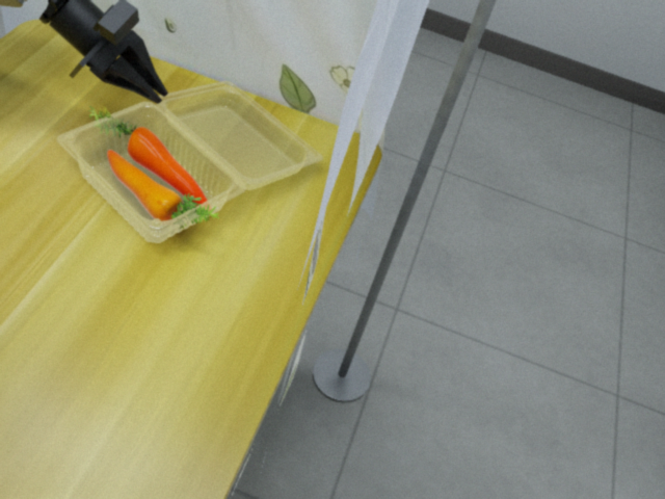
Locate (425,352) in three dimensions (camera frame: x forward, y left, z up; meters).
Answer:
(1.721, -0.233, -0.259)

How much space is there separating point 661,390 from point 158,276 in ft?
4.848

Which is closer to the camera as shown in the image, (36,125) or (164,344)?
(164,344)

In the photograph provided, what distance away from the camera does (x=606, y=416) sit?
170.1 cm

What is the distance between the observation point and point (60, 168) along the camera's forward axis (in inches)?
35.15

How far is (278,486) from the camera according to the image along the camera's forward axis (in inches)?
56.41

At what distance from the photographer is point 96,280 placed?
79.3 cm

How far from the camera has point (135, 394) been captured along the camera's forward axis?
71.1cm

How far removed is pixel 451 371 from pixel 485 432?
0.170 meters

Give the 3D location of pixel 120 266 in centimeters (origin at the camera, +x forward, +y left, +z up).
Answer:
(81.1, 25.1, -2.0)

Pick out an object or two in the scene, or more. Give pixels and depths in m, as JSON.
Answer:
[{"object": "red-orange carrot", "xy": [140, 140], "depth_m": 0.886}]

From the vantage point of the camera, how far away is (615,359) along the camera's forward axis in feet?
5.984

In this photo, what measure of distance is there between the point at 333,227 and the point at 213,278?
18.2cm

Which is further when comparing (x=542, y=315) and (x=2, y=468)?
(x=542, y=315)

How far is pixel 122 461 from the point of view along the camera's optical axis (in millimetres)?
664

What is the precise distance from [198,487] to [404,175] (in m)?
1.589

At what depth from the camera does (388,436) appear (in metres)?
1.554

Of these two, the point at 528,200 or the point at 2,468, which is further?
the point at 528,200
